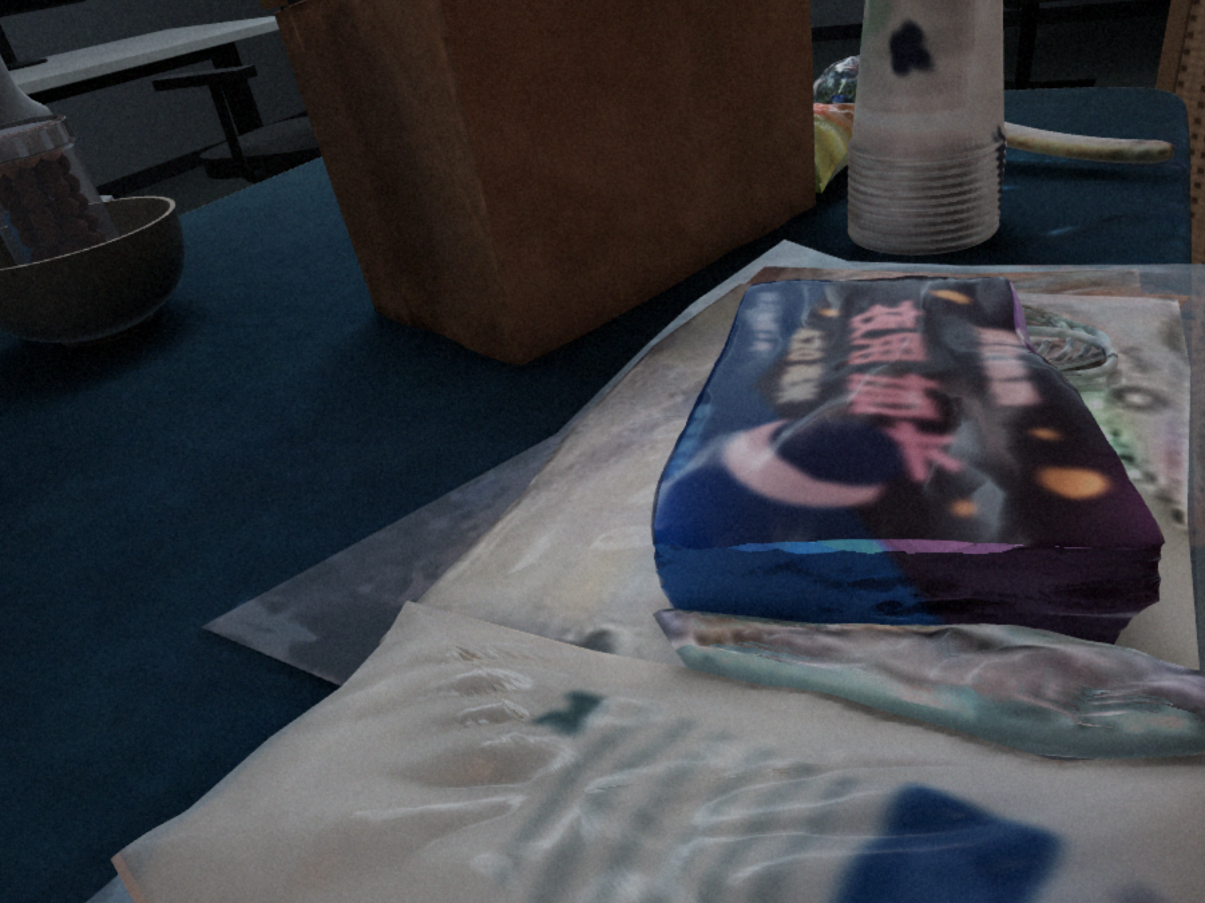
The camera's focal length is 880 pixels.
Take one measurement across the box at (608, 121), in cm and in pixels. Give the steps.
True size ≈ 25.6 cm
Endpoints: (334, 194), (813, 67)
Apparent size = √((813 − 334)² + (194 − 67)²) = 496 px
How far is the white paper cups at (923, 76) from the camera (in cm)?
38.8
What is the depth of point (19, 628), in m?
0.282
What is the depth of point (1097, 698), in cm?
17.1
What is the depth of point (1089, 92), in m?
0.643
